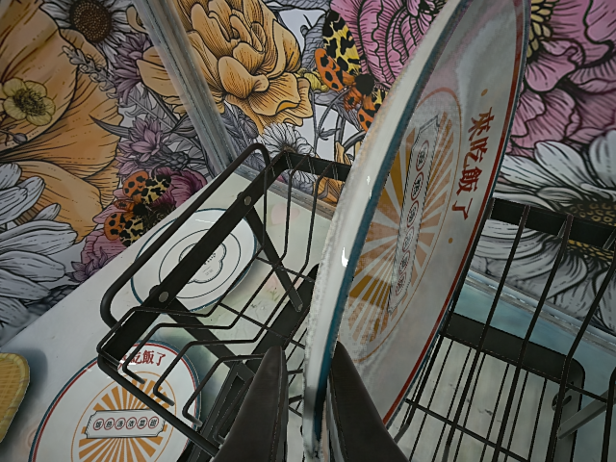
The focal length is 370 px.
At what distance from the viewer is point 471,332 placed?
1.269 ft

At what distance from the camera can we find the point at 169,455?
399mm

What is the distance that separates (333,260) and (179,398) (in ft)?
1.448

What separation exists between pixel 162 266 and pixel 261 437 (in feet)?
1.858

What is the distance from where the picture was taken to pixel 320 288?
3.20 inches

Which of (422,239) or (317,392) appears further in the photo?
(422,239)

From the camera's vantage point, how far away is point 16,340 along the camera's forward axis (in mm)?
556

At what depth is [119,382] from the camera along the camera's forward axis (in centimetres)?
20.1

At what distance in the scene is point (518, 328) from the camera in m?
0.427

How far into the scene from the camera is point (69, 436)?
43.7cm

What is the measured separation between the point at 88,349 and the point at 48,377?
0.056m

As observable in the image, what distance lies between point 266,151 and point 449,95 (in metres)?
0.165

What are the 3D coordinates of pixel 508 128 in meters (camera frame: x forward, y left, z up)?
(0.207, -0.111, 0.057)

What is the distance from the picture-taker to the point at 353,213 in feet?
0.237

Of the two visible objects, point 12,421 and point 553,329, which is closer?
point 553,329

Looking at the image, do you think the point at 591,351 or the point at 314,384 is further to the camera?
the point at 591,351

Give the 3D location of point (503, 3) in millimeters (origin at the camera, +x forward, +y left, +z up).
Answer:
(129, -68, 79)
